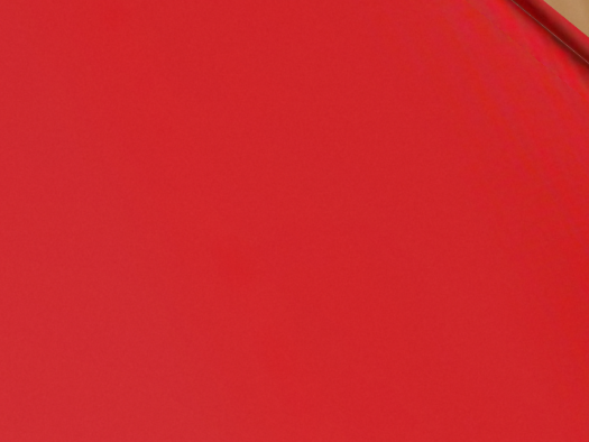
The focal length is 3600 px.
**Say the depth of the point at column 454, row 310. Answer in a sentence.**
The depth is 466 millimetres.

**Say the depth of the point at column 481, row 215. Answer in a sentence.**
The depth is 472 millimetres.

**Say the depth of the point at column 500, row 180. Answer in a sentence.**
The depth is 475 millimetres.

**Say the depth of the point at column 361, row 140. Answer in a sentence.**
The depth is 475 millimetres.

